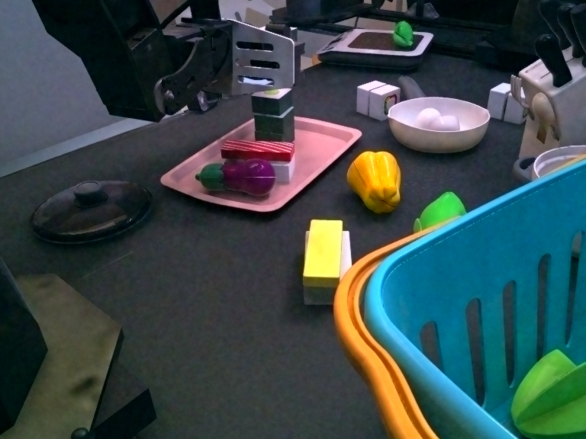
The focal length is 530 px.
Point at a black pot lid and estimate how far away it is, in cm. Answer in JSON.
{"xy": [70, 218], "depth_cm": 49.8}
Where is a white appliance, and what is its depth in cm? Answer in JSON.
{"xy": [359, 50], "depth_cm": 87.4}
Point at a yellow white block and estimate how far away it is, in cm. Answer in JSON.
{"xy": [326, 238], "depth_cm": 42.0}
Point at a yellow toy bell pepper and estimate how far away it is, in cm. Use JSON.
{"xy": [375, 206], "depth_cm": 49.7}
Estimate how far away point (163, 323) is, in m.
0.393
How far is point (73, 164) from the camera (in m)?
0.627
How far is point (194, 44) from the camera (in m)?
0.406
